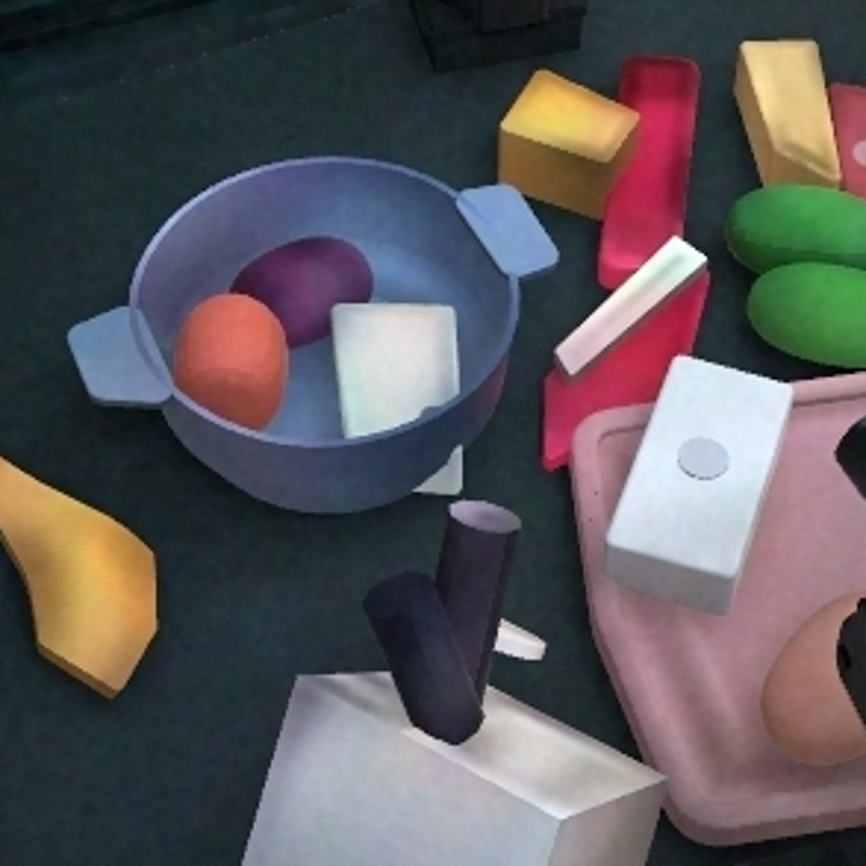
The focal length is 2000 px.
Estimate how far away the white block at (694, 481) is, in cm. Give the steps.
Actual size ≈ 4.1 cm
Edge pixels: (633, 462), (762, 503)
Size in pixels = sqrt((762 - 633)^2 + (503 - 462)^2) = 135 px
Depth = focal length * actual size / size in pixels = 2000 * 4.1 / 135 = 60.7 cm
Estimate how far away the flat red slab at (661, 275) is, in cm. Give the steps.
Actual size ≈ 3.8 cm
Edge pixels: (598, 260), (706, 286)
Size in pixels = sqrt((706 - 598)^2 + (286 - 260)^2) = 111 px
Depth = focal length * actual size / size in pixels = 2000 * 3.8 / 111 = 68.5 cm
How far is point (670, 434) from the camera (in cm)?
61.7
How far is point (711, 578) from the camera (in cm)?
58.5
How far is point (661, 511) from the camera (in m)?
0.598
